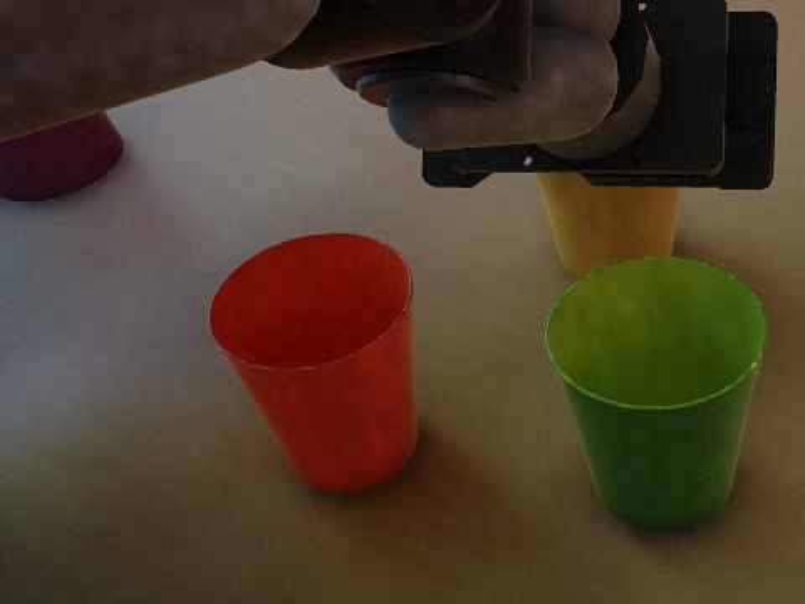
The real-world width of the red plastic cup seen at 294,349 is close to seven centimetres.
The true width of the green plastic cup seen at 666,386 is seven centimetres.
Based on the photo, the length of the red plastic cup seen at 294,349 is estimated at ten centimetres.
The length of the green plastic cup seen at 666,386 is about ten centimetres.
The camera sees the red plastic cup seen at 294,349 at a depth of fifty-one centimetres.
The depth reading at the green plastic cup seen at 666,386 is forty-nine centimetres.
